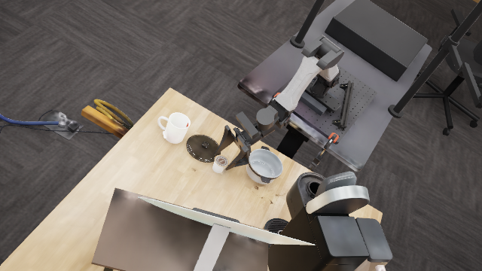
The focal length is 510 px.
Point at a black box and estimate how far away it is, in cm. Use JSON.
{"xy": [392, 49], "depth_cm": 234.3}
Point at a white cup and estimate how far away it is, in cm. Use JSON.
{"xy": [175, 130], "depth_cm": 167.4}
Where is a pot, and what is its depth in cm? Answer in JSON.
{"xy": [265, 168], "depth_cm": 180.0}
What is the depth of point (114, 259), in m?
1.160
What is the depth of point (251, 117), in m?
3.062
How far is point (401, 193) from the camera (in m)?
3.089
